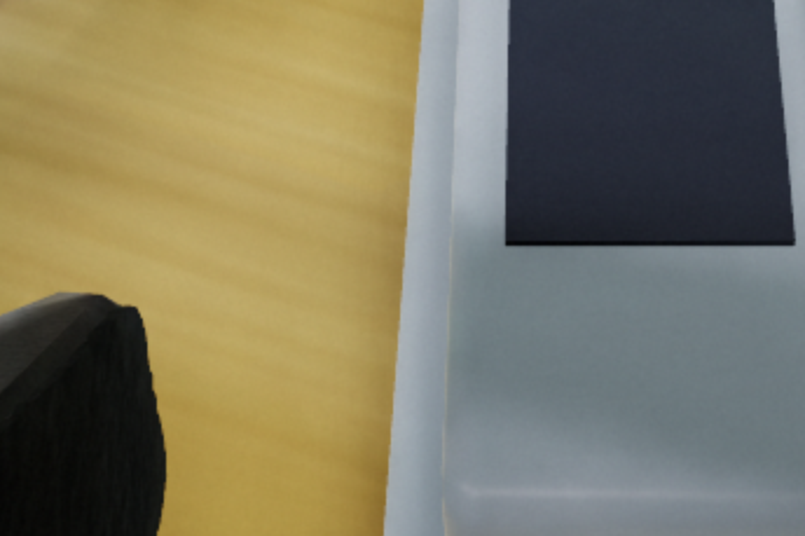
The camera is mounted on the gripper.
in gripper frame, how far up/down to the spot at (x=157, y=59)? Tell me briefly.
It's 2.1 cm down.
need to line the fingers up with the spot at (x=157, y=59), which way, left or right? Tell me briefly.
Hmm, left.
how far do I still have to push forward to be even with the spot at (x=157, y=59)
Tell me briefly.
7.1 cm along the approach axis.
